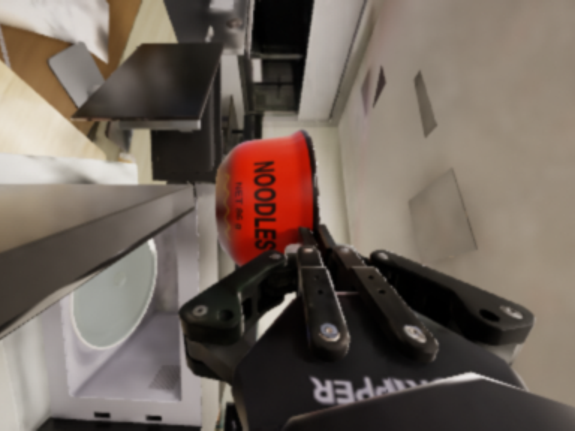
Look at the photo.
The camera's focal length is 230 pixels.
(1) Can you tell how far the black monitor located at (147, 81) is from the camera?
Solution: Roughly 71.8 cm.
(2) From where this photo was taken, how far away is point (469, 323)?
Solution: About 8.9 cm from the camera.
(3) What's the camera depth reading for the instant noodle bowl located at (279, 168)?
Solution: Somewhere near 16.6 cm.
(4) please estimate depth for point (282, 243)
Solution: 16.6 cm, roughly.
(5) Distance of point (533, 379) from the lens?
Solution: Maybe 126.8 cm.
